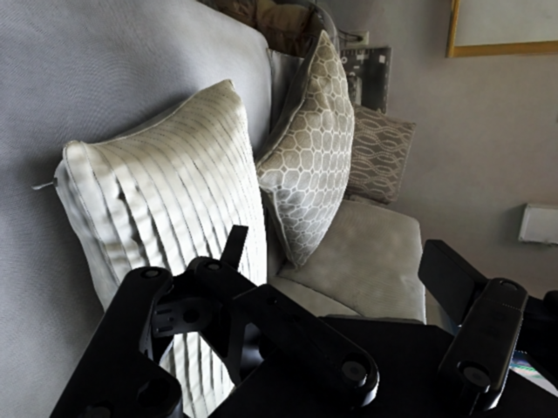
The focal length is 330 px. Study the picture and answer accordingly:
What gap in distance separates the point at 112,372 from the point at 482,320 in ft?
0.297

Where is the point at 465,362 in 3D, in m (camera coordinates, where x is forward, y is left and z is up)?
(0.073, -0.042, -0.034)

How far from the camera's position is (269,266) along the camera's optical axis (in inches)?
39.00

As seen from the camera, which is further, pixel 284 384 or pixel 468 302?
pixel 468 302

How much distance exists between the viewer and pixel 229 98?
1.315 ft

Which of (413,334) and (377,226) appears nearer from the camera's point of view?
(413,334)

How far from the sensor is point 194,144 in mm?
308

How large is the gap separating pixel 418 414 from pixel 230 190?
0.913ft

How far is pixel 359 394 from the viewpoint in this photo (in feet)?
0.205

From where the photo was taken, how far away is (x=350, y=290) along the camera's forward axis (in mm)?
994

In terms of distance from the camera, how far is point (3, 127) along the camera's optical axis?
0.243 m

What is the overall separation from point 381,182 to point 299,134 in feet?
3.348

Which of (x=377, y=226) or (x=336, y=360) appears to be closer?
(x=336, y=360)

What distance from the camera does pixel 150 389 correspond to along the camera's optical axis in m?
0.066

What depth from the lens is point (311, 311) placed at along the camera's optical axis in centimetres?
81.0

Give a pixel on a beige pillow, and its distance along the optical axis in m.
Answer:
(312,156), 0.729 m

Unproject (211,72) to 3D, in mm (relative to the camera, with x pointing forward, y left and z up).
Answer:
(507, 105, 212)

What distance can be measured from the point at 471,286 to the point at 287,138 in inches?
24.18
